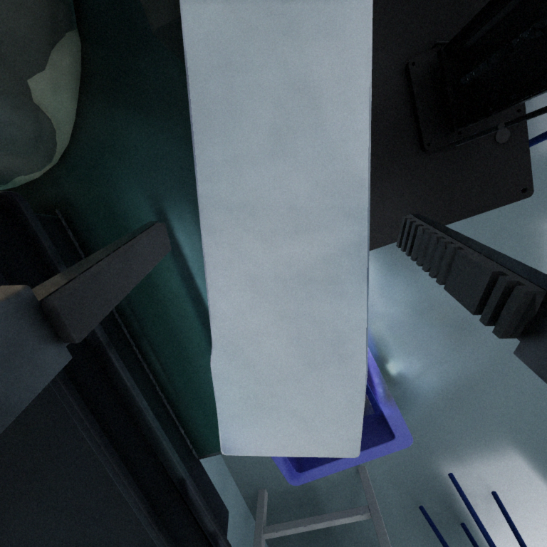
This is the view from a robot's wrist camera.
From where the picture was taken, the long white block at (263,228) is about 0.098 m away.
From where the picture was taken, the surface at (30,473) is about 0.168 m away.
From where the picture was taken, the surface at (362,356) is about 0.111 m away.
From where the picture was taken, the surface at (444,75) is about 0.432 m away.
From where the picture was taken, the surface at (511,398) is about 1.023 m away.
From where the picture was taken, the surface at (302,139) is about 0.090 m away.
The camera depth at the surface at (282,448) is 0.126 m.
The image puts the surface at (364,391) at a depth of 0.115 m.
